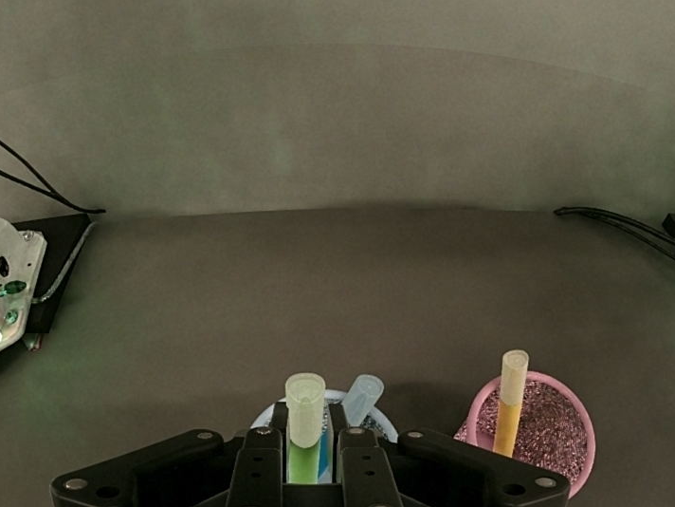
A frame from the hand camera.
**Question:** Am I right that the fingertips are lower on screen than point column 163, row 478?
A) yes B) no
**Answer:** B

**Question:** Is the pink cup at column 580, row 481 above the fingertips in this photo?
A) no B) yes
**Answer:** A

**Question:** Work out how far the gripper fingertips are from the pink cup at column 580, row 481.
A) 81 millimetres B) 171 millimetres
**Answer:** B

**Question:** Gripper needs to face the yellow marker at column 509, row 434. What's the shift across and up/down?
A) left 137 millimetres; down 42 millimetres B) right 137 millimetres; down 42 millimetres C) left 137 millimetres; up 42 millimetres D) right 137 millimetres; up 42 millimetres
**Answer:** B

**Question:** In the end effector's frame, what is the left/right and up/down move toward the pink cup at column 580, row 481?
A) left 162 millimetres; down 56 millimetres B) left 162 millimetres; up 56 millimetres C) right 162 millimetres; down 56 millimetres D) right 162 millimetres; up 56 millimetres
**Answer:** C

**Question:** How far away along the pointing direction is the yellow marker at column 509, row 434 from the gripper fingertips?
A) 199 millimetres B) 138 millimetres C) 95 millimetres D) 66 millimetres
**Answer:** D

